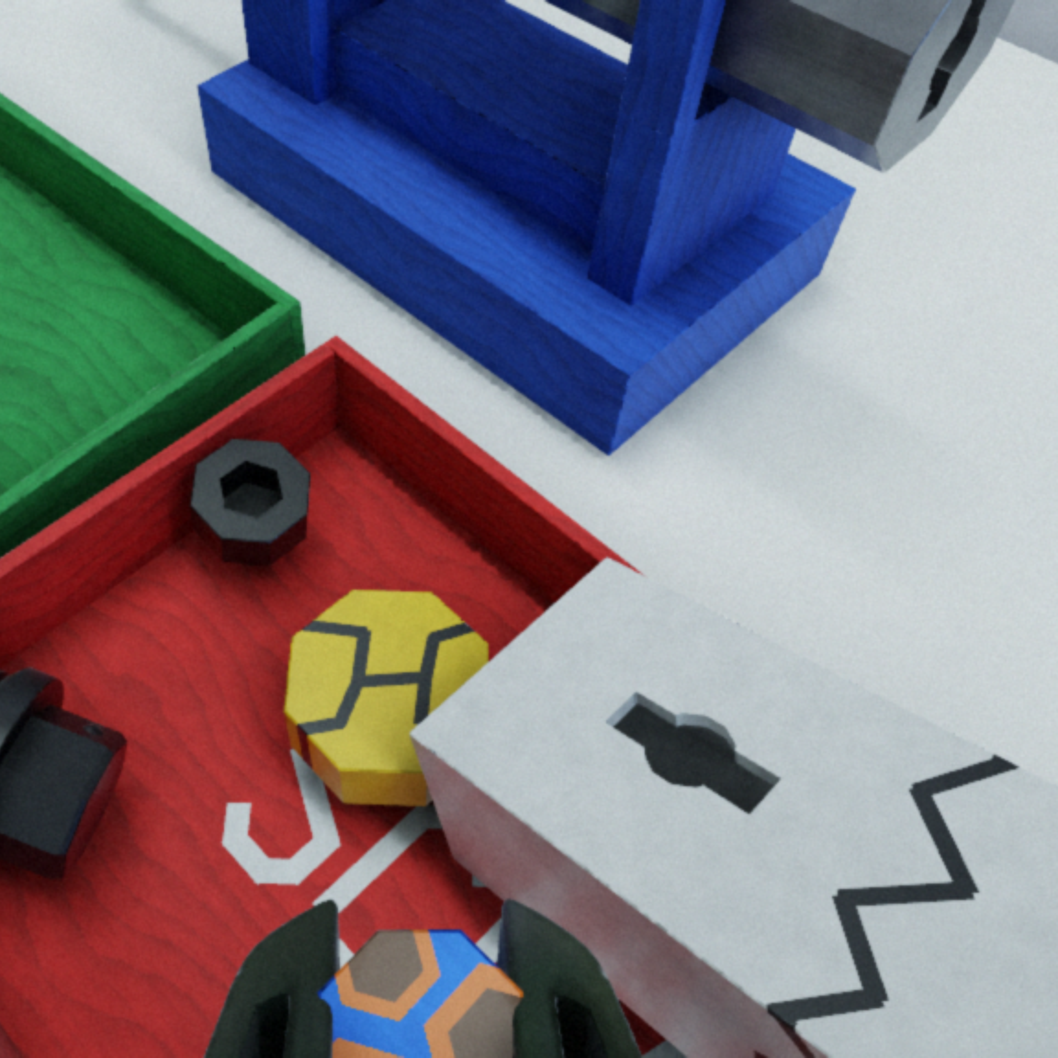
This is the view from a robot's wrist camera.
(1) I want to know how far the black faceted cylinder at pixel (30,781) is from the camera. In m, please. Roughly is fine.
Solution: 0.18 m
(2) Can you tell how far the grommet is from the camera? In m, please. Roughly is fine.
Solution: 0.24 m
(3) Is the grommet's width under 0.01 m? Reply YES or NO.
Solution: NO
